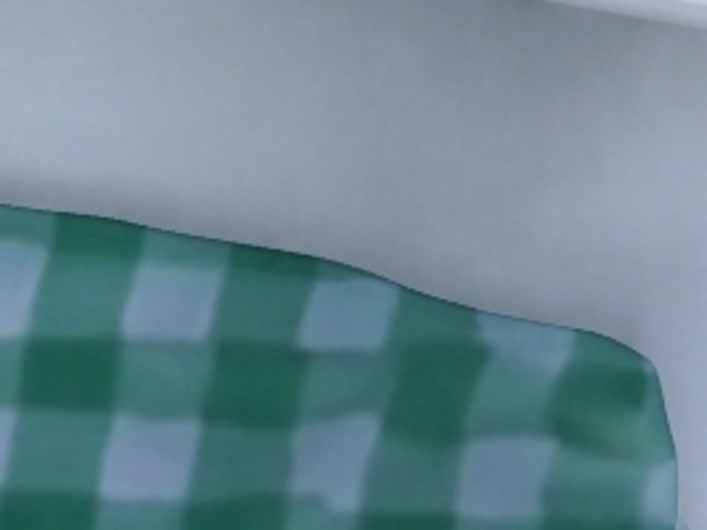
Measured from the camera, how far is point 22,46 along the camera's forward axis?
2.657 feet

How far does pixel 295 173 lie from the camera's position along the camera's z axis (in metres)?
0.795

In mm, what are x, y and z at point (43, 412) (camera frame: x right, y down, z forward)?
(-111, 53, 688)

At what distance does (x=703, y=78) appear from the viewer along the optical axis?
817mm

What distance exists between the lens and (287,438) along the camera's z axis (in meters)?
0.682

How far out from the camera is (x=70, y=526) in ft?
2.215

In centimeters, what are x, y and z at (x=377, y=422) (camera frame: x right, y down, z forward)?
(0.9, 5.9, 68.4)

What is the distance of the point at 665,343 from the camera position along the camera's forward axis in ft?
2.543

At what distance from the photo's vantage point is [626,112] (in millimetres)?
810

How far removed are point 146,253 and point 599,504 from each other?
195mm

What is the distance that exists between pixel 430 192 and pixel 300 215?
57 mm

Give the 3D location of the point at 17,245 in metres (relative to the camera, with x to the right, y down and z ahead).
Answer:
(-0.124, -0.008, 0.706)

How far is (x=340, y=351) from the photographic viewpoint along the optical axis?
0.691 m

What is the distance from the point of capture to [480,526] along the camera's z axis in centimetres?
67.7
